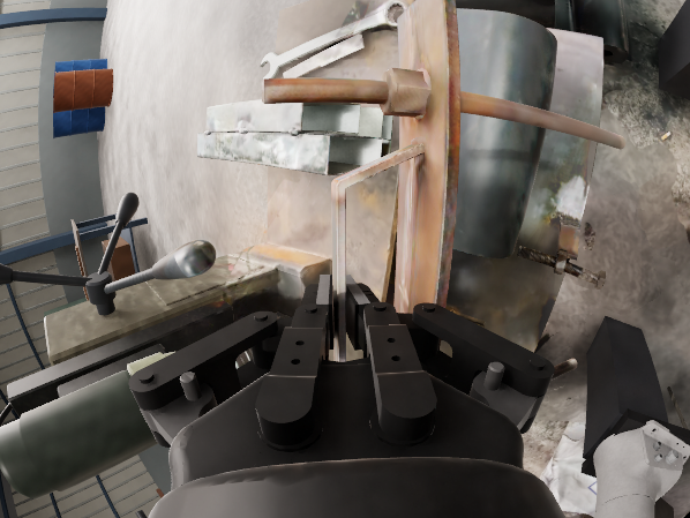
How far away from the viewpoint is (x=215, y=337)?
0.316 ft

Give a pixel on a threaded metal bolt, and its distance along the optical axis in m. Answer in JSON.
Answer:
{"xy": [593, 277], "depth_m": 0.321}

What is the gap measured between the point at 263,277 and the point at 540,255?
383 mm

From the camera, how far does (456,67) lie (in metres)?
0.095

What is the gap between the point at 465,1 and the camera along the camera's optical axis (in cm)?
47.2

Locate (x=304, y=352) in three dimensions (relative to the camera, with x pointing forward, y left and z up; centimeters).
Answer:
(8.2, 1.1, -2.5)

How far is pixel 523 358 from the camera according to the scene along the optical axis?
0.081m

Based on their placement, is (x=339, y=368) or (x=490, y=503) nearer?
(x=490, y=503)

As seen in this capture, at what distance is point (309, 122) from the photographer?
390mm

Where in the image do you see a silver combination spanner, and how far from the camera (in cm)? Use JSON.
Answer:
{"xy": [336, 37], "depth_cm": 34.2}

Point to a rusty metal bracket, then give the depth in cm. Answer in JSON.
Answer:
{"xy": [425, 139], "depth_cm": 12.0}

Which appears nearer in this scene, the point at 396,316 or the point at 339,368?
the point at 339,368

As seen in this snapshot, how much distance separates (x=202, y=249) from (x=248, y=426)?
196 millimetres

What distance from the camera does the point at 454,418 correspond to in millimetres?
64

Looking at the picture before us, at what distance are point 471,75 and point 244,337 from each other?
34.4cm

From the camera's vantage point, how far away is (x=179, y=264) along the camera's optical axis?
0.229 m

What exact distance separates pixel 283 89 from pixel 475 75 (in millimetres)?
282

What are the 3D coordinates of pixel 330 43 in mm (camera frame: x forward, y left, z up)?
(352, 19, 292)

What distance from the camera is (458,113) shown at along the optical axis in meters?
0.101

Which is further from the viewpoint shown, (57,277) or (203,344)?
(57,277)
